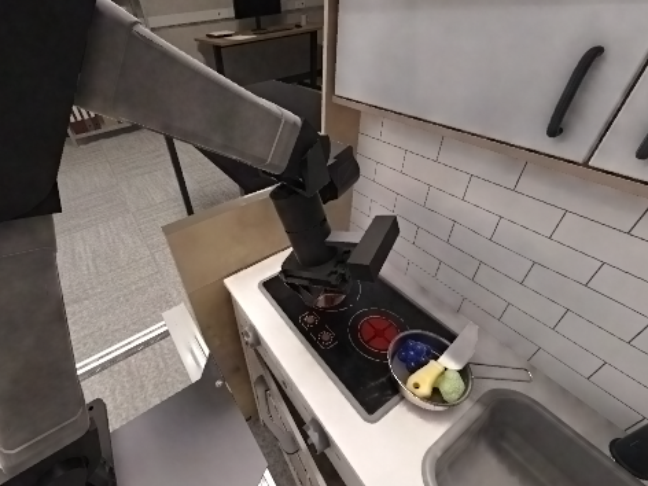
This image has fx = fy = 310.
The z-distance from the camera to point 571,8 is 0.245 m.
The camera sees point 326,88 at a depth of 0.435 m.
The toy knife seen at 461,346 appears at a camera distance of 0.445 m.
